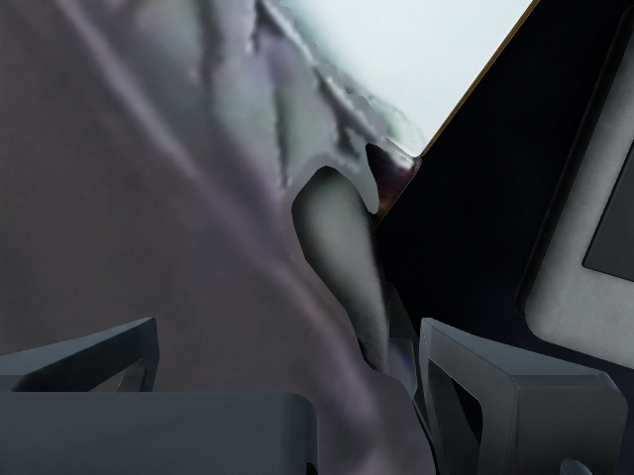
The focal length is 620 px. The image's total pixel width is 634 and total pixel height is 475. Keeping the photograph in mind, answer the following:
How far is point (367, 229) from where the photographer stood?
0.329 meters

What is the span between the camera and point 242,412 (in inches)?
3.97

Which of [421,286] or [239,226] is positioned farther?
[421,286]

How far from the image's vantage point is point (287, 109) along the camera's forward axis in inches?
11.58

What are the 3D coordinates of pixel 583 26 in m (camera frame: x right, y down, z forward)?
(0.401, -0.317, 0.924)

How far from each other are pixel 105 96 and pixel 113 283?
3.56 inches

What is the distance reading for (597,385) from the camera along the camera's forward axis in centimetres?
10.6

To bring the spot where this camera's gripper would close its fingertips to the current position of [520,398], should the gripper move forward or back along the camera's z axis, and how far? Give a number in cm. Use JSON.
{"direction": "back", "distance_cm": 8.0}

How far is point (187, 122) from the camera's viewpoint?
29.7 cm

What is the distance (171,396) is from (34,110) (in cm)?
22.6

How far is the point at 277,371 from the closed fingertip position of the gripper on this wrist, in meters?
0.131

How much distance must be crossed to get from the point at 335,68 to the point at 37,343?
19.2 cm

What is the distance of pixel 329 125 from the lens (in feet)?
0.989

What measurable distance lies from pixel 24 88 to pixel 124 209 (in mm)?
70

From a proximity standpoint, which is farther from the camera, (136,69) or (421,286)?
(421,286)

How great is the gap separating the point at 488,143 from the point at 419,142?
731mm

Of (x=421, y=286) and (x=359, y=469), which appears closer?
(x=359, y=469)

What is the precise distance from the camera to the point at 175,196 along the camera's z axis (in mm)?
303

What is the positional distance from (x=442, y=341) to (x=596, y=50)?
0.920 metres

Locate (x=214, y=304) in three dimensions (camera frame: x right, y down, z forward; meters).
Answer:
(-0.051, 0.033, 0.307)

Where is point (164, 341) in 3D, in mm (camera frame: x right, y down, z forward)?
(-76, 52, 307)

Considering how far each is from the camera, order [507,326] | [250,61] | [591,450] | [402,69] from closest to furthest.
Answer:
[591,450]
[250,61]
[402,69]
[507,326]

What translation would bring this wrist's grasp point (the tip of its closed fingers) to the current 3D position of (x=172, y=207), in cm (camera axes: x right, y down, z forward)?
(-6.3, -4.5, 11.7)

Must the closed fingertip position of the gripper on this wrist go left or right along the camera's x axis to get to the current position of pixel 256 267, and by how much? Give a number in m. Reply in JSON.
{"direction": "left", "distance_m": 0.021}

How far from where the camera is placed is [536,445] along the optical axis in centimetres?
11.1

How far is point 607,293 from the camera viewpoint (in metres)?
0.842

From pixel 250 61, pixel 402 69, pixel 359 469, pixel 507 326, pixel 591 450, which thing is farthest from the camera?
pixel 507 326
